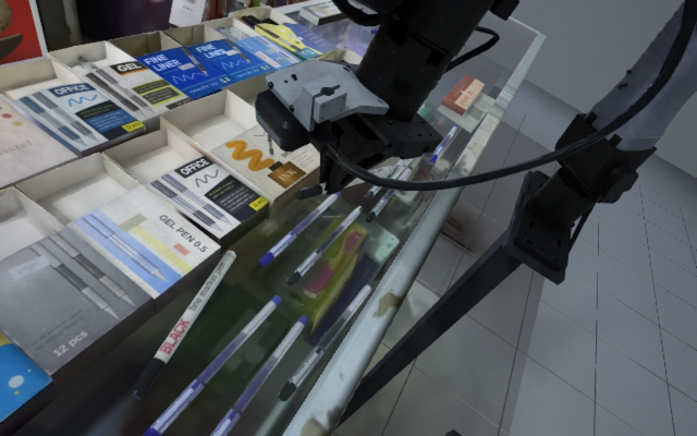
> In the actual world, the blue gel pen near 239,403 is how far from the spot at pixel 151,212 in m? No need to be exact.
~0.17 m.
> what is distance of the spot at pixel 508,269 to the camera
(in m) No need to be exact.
~0.59 m.
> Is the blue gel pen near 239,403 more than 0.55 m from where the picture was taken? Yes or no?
No.
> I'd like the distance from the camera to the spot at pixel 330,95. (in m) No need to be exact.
~0.22 m.
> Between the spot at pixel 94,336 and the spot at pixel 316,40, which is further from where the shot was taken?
The spot at pixel 316,40.
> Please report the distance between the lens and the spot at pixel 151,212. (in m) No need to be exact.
~0.32 m.
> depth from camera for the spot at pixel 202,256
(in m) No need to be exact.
~0.31 m.
